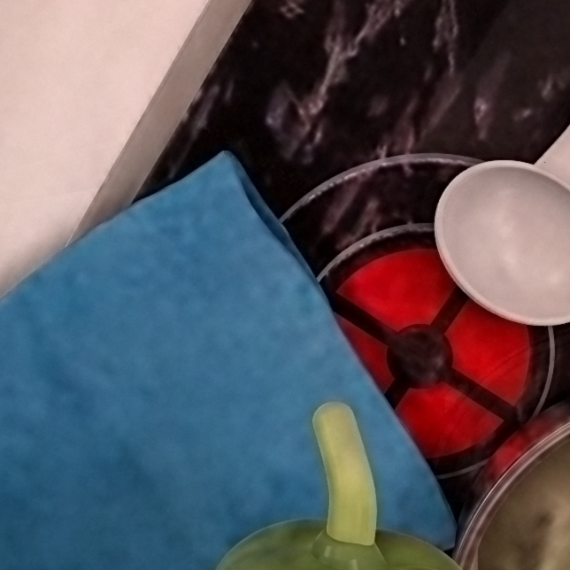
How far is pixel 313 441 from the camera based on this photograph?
23.6 cm

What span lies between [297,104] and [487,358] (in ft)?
0.237

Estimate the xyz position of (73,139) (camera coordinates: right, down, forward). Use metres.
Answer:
(-0.048, -0.033, 0.235)

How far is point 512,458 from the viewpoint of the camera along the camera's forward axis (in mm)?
225

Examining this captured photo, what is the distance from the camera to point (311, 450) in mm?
236

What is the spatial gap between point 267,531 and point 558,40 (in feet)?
0.408

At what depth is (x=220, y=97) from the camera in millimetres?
228

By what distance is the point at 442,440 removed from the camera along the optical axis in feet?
0.789

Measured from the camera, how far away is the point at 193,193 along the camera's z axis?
0.225 metres

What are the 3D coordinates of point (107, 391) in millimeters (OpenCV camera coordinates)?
(-41, 25, 235)

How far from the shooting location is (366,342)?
0.777ft

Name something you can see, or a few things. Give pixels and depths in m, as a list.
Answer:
- scoop (506, 224): 0.228 m

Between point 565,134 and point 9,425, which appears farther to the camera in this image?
point 9,425

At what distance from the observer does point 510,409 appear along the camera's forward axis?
23.9 cm

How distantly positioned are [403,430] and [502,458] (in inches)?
0.91

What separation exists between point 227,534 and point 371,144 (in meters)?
0.097

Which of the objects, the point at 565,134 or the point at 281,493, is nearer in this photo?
the point at 565,134
